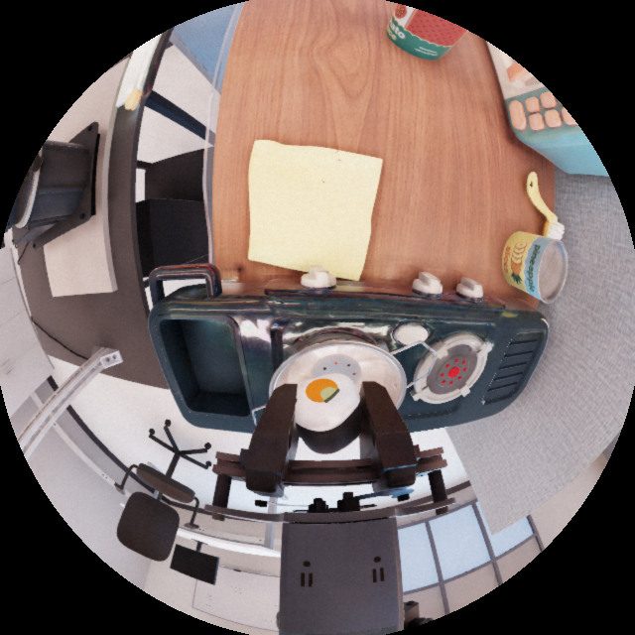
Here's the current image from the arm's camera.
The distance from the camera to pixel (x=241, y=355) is 16.8 centimeters.
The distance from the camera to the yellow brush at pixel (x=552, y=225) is 13.8 centimeters.
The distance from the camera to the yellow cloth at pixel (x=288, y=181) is 14.8 centimeters.
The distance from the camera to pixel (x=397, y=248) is 17.9 centimeters.
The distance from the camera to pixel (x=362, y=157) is 14.0 centimeters.
